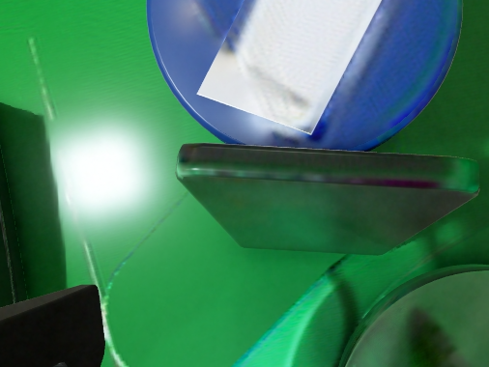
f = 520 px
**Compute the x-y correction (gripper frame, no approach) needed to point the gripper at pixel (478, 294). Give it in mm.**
Right 71 mm; down 70 mm.

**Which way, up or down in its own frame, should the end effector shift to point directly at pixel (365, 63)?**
Up.

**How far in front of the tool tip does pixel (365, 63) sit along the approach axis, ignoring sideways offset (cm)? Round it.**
6 cm.

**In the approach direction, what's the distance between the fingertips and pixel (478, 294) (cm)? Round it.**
12 cm.

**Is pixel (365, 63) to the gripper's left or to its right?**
Right.

